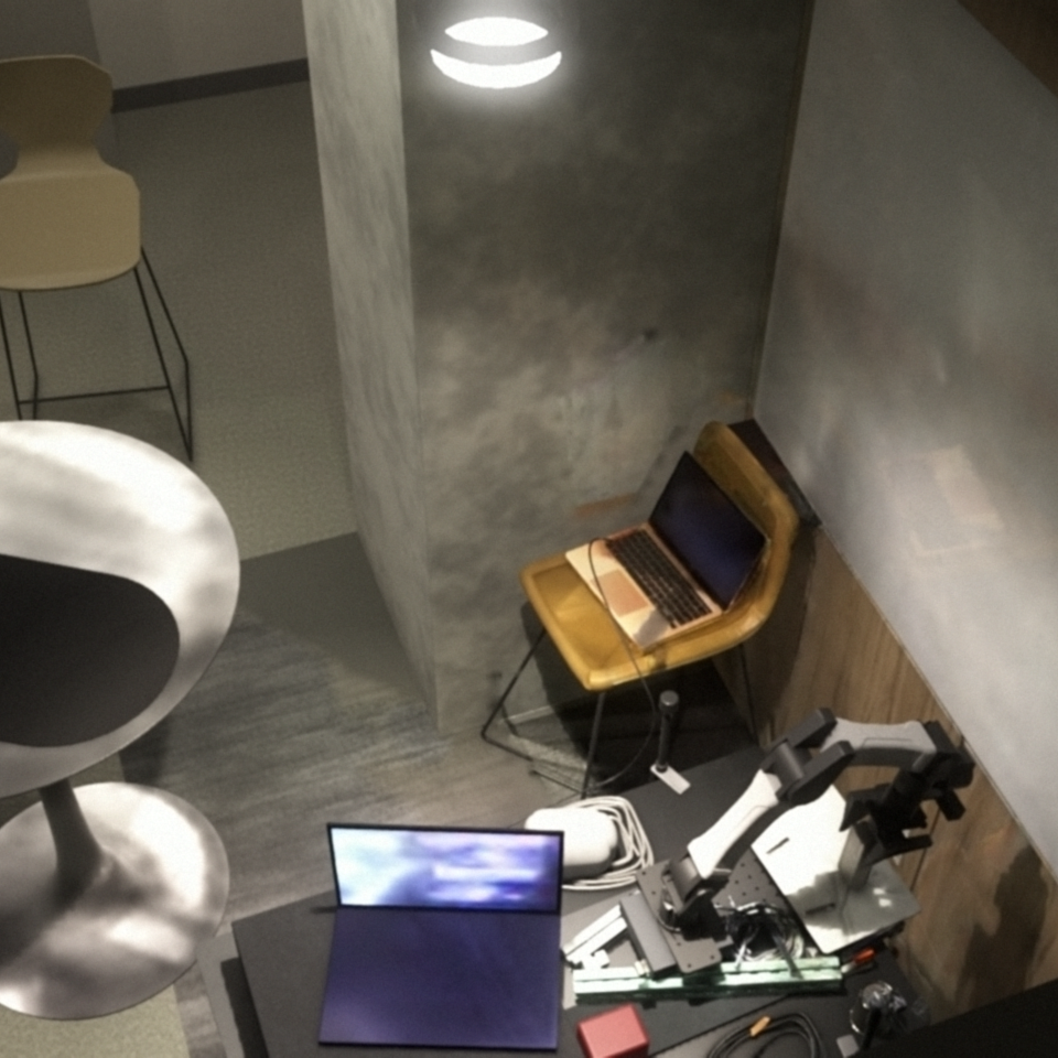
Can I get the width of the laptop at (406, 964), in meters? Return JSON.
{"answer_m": 0.4}

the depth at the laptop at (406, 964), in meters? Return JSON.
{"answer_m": 2.5}

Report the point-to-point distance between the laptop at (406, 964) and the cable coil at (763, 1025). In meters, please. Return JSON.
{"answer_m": 0.6}

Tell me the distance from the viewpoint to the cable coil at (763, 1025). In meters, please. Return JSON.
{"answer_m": 2.6}

